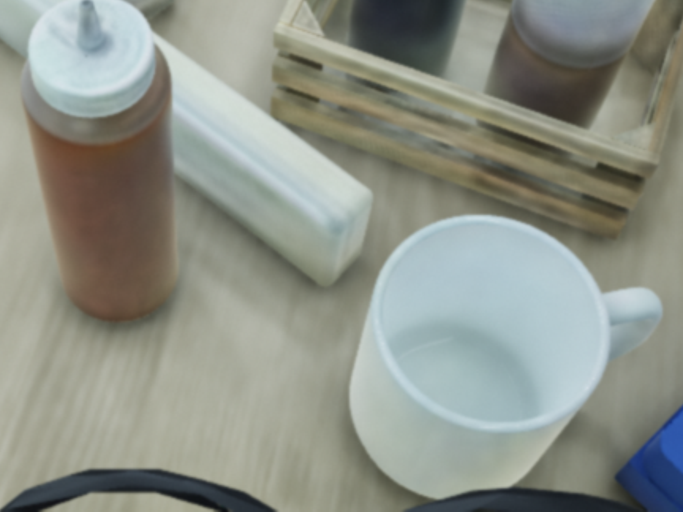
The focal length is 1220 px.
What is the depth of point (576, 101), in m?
0.482
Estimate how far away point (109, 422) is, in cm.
47.3
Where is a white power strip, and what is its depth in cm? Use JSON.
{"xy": [280, 204], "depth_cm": 47.7}
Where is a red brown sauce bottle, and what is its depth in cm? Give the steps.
Pixel: (98, 250)
Opposite edges: (42, 195), (173, 177)
Size in the image = sqrt((173 - 42)^2 + (195 - 177)^2) = 132 px
Actual size ≈ 4.6 cm
Depth = focal length * actual size / size in the image = 1220 * 4.6 / 132 = 42.5 cm
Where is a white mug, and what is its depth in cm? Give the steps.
Pixel: (486, 310)
Opposite edges: (373, 460), (564, 245)
Size in the image = sqrt((564 - 373)^2 + (460 - 245)^2) = 288 px
Actual size ≈ 10.5 cm
Depth = focal length * actual size / size in the image = 1220 * 10.5 / 288 = 44.5 cm
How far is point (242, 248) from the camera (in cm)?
51.3
